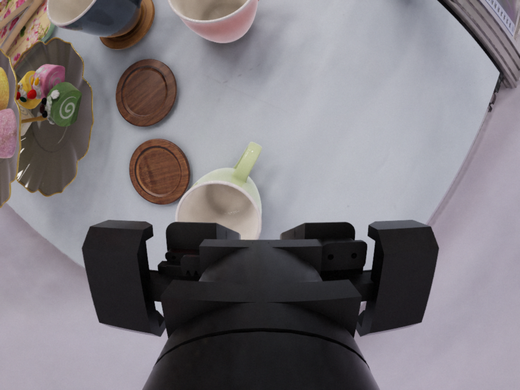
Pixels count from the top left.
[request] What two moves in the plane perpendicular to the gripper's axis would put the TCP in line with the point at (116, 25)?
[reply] Left by 17 centimeters; up by 23 centimeters.
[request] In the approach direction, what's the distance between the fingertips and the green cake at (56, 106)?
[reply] 5 centimeters.
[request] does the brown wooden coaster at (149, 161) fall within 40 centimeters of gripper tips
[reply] Yep.
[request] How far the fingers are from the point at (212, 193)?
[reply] 14 centimeters.
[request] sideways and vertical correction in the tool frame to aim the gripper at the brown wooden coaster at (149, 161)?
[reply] Left by 15 centimeters; up by 7 centimeters.
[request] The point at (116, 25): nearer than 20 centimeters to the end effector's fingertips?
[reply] Nope.
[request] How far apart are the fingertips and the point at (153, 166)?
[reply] 20 centimeters.
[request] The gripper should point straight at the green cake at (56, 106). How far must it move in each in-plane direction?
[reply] Left by 27 centimeters; up by 15 centimeters.
